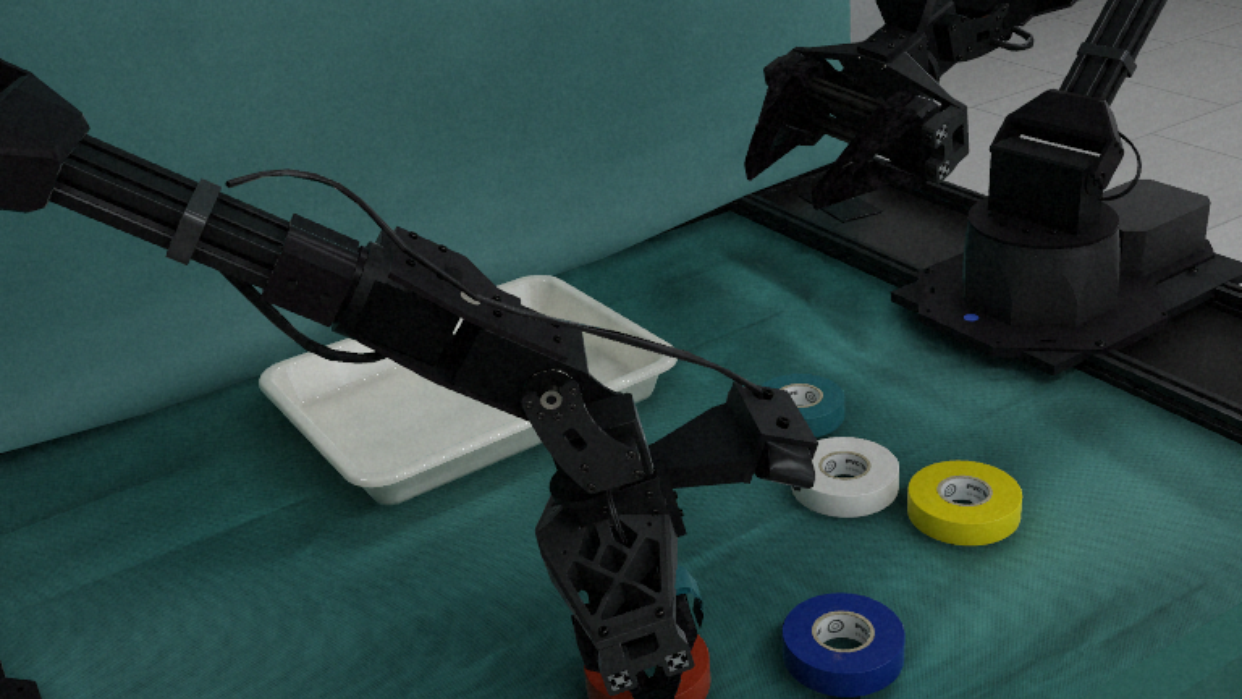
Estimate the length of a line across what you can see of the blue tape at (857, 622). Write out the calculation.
Actual size ≈ 7.1 cm
Opposite edges: (782, 644), (904, 644)
Size in the image = 904 - 782 = 122 px
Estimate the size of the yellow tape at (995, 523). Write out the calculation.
Actual size ≈ 7.6 cm
Opposite edges: (907, 503), (1021, 503)
Size in the image = 1021 - 907 = 114 px
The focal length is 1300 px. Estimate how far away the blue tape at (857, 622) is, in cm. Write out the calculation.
Distance from the camera = focal length * actual size / size in the image = 1300 * 7.1 / 122 = 75.7 cm
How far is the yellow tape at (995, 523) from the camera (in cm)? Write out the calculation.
Distance from the camera = focal length * actual size / size in the image = 1300 * 7.6 / 114 = 86.7 cm
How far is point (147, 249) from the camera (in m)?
1.102
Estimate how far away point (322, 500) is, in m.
0.988
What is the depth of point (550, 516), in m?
0.693
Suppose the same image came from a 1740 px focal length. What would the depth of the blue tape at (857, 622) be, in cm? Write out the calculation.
Distance from the camera = focal length * actual size / size in the image = 1740 * 7.1 / 122 = 101.3 cm
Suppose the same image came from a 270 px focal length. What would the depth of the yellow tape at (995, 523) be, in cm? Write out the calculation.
Distance from the camera = focal length * actual size / size in the image = 270 * 7.6 / 114 = 18.0 cm
